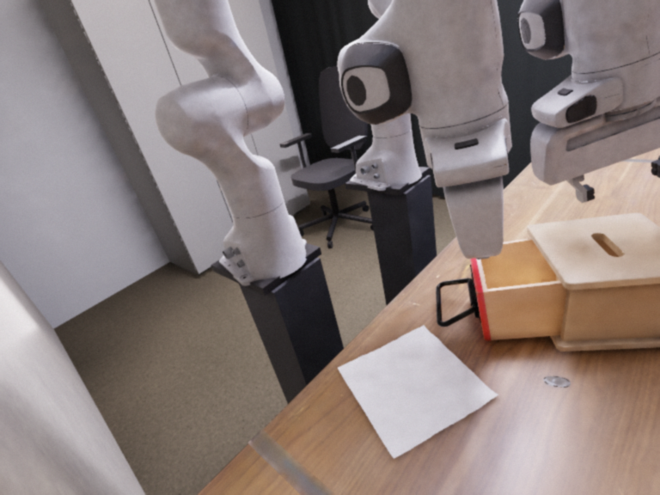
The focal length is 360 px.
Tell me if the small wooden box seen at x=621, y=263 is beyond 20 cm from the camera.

yes

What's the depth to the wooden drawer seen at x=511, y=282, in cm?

About 59 cm from the camera.

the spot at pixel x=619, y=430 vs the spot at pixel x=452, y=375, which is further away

That's the spot at pixel x=452, y=375.

